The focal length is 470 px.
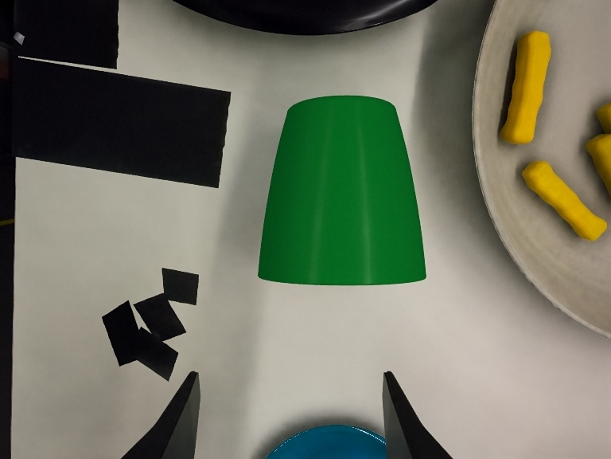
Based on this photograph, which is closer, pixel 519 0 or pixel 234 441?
pixel 519 0

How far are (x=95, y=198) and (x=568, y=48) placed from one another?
0.841 ft

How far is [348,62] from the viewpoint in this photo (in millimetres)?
241

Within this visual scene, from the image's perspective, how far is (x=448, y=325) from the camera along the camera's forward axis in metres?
0.270

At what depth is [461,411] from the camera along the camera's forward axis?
0.921ft

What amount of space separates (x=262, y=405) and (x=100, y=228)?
5.32 inches

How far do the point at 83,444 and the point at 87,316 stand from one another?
7.9cm

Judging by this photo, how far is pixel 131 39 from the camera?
23.5 centimetres

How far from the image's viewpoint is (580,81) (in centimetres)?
24.2

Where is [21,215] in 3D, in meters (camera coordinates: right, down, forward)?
(-0.150, -0.007, 0.249)

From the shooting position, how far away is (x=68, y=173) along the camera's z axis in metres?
0.246

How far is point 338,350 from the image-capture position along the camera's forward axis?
27.0 cm

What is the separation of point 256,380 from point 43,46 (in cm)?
20.9

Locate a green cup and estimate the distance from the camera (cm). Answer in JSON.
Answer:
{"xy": [348, 238], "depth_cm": 18.3}

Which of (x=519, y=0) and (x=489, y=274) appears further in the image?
(x=489, y=274)

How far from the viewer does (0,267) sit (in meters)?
1.024

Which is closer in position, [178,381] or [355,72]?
[355,72]

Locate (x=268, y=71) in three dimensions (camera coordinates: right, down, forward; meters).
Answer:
(-0.019, -0.081, 0.240)
